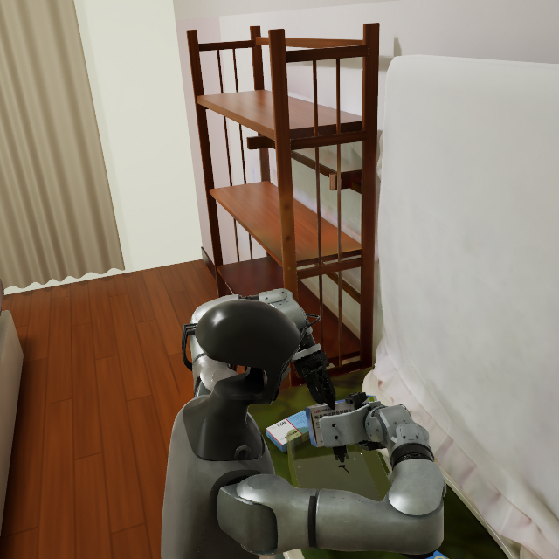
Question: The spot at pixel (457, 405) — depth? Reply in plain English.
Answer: The distance from the camera to the spot at pixel (457, 405) comes out to 103cm.

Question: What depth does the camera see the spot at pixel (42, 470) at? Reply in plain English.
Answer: The distance between the lens and the spot at pixel (42, 470) is 224cm.

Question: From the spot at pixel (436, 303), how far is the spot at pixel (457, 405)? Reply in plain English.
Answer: The straight-line distance between the spot at pixel (436, 303) and the spot at pixel (457, 405) is 20cm.

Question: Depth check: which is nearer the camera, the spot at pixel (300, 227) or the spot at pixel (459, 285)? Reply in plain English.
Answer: Of the spot at pixel (300, 227) and the spot at pixel (459, 285), the shallower in depth is the spot at pixel (459, 285).

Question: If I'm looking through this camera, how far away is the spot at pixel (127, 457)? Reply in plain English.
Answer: In camera coordinates, the spot at pixel (127, 457) has a depth of 228cm.

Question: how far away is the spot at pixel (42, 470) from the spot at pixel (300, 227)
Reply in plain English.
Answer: The direct distance between the spot at pixel (300, 227) and the spot at pixel (42, 470) works out to 156cm.

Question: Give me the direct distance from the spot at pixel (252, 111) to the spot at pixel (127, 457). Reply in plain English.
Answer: A string stretched from the spot at pixel (252, 111) to the spot at pixel (127, 457) would measure 156cm.

